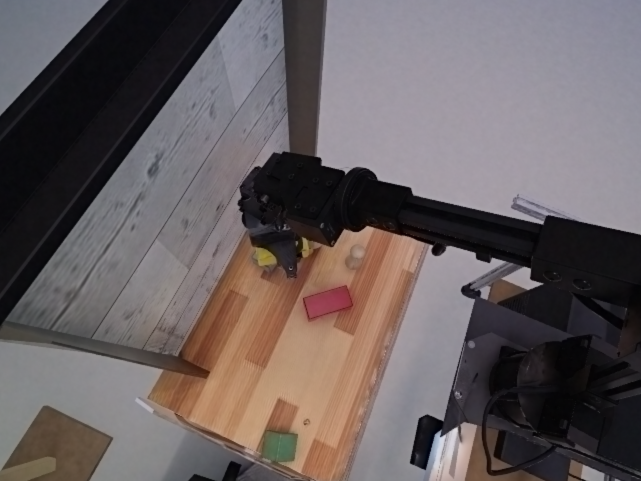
distance from camera to the surface at (341, 237): 0.58 m
measured depth of the surface at (621, 265): 0.19 m
3D distance between the surface at (621, 265) and the surface at (338, 429): 0.41 m
distance from camera to the surface at (335, 322): 0.54 m
range the surface at (631, 460) to the surface at (335, 322): 0.36 m
dist the surface at (341, 237) to the surface at (609, 398): 0.36 m
